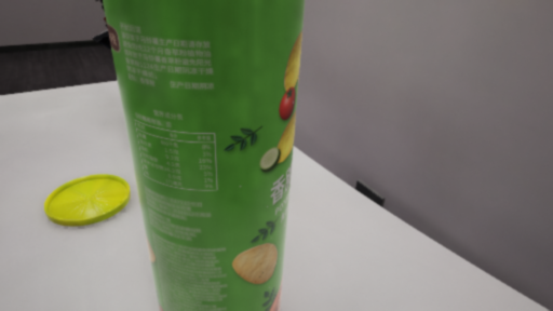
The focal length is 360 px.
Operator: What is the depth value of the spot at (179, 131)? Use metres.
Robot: 0.112 metres
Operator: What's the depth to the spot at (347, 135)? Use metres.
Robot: 0.877 metres
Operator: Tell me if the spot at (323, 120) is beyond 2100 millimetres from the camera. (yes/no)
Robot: No
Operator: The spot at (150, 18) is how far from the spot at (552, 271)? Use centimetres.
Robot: 66.4 centimetres
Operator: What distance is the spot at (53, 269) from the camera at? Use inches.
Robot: 10.5 inches
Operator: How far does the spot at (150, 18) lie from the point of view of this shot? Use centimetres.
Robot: 9.7 centimetres
